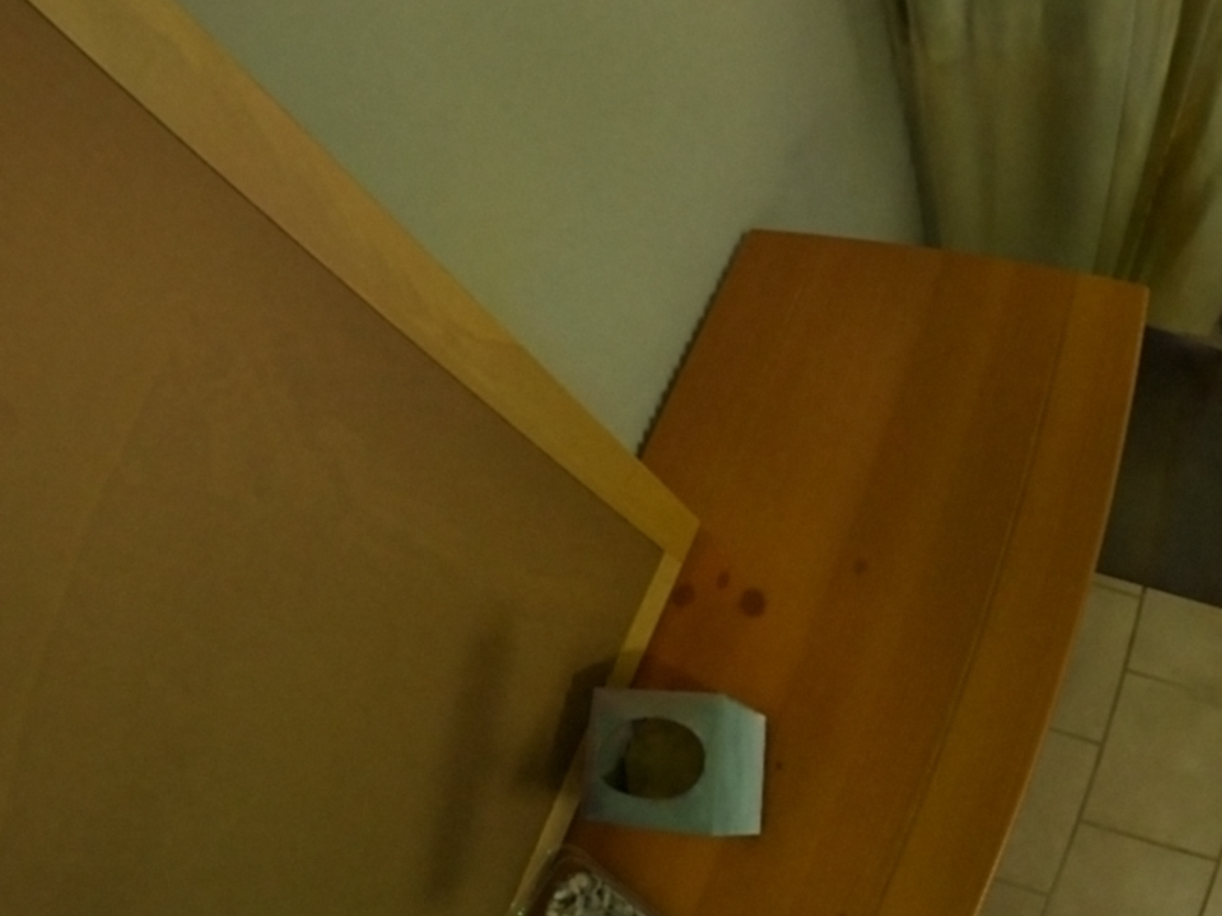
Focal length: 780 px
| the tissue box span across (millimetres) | 110 |
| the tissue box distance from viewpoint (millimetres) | 674 |
